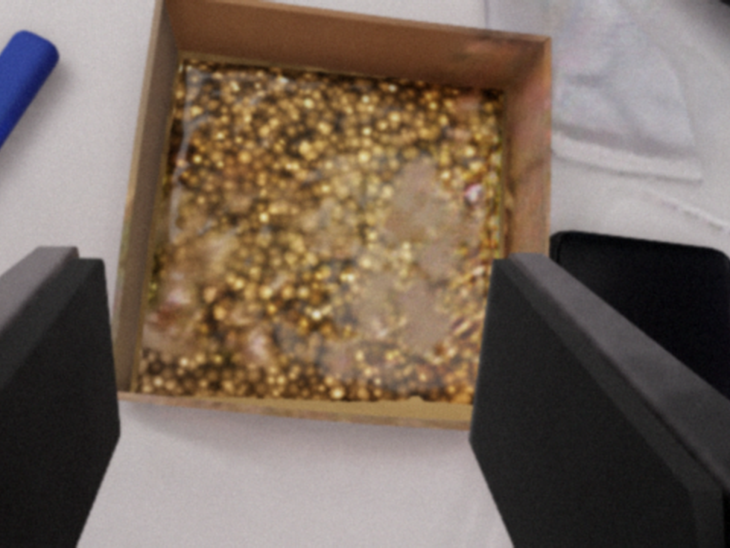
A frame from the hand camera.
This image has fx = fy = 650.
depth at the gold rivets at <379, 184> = 26.4 centimetres
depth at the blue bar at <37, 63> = 25.1 centimetres
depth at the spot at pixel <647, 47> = 29.5 centimetres
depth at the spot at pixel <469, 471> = 25.2 centimetres
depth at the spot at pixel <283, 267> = 25.2 centimetres
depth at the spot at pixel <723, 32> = 30.7 centimetres
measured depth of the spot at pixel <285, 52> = 26.5 centimetres
